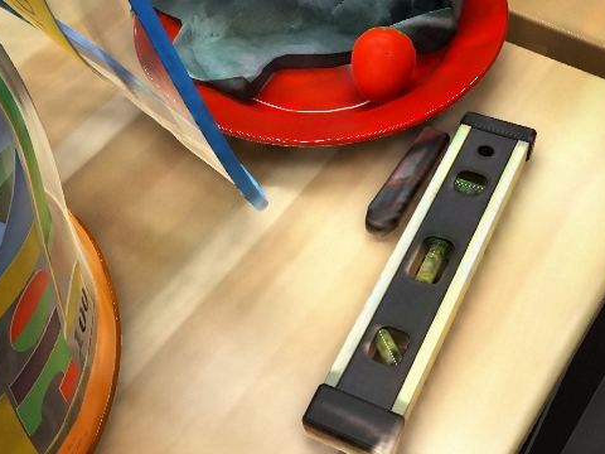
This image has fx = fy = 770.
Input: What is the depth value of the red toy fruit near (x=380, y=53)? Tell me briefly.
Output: Maybe 47.4 cm.
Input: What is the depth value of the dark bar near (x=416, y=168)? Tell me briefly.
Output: Maybe 45.8 cm.
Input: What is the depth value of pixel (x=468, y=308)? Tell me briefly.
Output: Maybe 41.2 cm.
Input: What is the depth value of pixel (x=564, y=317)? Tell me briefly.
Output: Maybe 40.5 cm.
